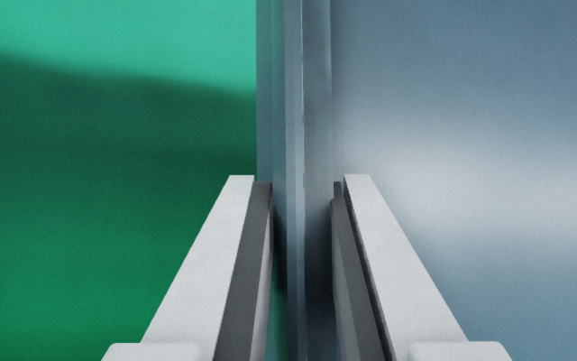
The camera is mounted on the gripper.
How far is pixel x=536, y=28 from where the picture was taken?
10.7 centimetres.
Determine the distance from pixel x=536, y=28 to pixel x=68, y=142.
27.5 centimetres.
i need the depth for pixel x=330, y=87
7.2 centimetres.
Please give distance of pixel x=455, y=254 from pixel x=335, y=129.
3.5 centimetres.
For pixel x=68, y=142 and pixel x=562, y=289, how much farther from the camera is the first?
19.5 centimetres.
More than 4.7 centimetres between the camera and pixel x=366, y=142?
Yes.
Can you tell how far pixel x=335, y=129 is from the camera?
8.4 centimetres.
